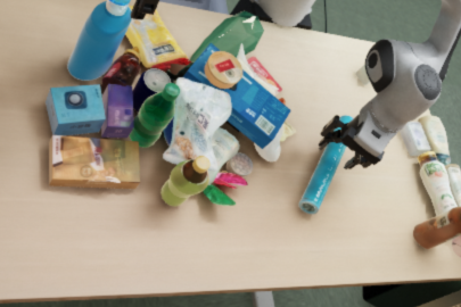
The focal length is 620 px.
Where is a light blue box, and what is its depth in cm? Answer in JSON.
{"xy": [72, 119], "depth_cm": 115.9}
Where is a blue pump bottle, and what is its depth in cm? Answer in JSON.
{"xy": [87, 67], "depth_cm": 122.1}
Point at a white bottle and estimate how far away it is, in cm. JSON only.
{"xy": [444, 200], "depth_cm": 153.1}
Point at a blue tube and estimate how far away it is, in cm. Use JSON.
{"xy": [306, 204], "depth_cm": 138.5}
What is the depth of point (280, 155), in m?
1.425
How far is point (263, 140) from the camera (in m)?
1.309
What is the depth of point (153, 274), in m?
1.152
